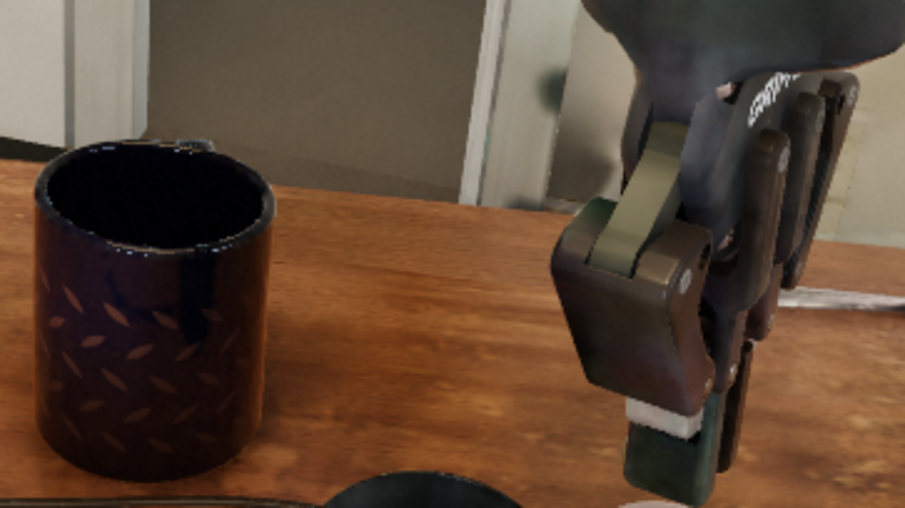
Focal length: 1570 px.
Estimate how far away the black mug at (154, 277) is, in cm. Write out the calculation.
Actual size ≈ 12.2 cm
Edge pixels: (154, 140), (154, 483)
Apparent size = 483 − 140 = 343 px
Distance = focal length × actual size ÷ apparent size = 1570 × 12.2 ÷ 343 = 55.8 cm
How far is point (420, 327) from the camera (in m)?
0.641
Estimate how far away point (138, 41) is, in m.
2.307
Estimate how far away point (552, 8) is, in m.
2.028
